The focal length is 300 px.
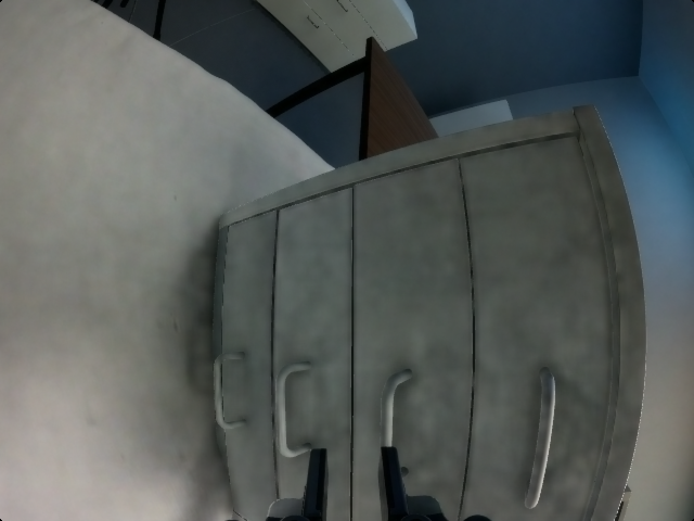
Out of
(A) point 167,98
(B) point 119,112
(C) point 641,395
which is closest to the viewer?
(C) point 641,395

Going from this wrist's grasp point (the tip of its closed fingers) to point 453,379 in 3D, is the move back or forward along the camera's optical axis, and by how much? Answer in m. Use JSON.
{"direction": "forward", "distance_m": 0.032}

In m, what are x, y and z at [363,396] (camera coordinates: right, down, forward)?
(0.011, 0.085, 0.173)

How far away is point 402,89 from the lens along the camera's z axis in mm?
1005

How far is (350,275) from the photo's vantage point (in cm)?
19.5

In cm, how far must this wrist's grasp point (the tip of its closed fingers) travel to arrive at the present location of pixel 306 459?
10.4

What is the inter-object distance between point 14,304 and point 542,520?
0.379m

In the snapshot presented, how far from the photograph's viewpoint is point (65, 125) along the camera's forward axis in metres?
0.160

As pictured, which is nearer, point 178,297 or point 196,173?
point 178,297

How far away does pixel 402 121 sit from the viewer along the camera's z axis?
3.067ft

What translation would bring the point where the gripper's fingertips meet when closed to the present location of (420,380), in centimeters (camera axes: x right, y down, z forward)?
(3.9, -2.2, 4.3)

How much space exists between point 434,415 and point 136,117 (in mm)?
354

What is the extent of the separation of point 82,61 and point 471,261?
1.250 ft

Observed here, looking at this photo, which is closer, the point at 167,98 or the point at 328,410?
the point at 328,410

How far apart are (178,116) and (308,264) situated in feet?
0.747

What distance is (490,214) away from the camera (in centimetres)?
15.0

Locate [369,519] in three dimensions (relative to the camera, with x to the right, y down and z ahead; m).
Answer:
(0.015, 0.179, 0.151)

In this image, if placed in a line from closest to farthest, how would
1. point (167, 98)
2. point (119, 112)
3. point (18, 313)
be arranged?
point (18, 313)
point (119, 112)
point (167, 98)

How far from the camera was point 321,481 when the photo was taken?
9.1cm

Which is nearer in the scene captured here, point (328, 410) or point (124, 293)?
point (328, 410)

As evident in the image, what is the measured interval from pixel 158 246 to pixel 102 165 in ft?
0.318

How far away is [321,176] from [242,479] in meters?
0.293

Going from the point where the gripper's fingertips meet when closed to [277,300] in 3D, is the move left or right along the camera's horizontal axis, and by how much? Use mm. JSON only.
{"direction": "left", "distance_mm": 59}

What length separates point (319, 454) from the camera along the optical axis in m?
0.106

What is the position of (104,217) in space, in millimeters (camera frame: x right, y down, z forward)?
(-212, -37, 198)

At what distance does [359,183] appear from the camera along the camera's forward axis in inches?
8.00

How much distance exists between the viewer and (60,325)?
0.155m
